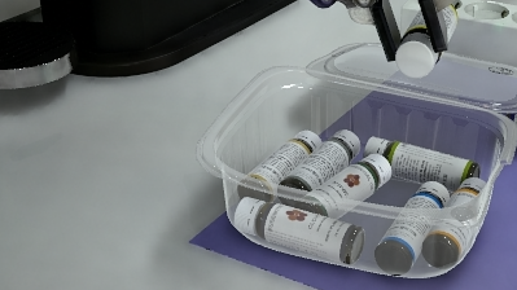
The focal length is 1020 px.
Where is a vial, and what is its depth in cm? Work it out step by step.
Location: (413, 58)
Edge pixels: (403, 36), (439, 59)
Span in the image = √((439 − 403)² + (59 − 36)²) = 43 px
Real span ≈ 2.3 cm
Depth = focal length × real span ÷ span in the image = 1020 × 2.3 ÷ 43 = 54.6 cm
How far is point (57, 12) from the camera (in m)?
0.816
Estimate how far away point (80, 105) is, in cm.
77.4
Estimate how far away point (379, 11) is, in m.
0.529
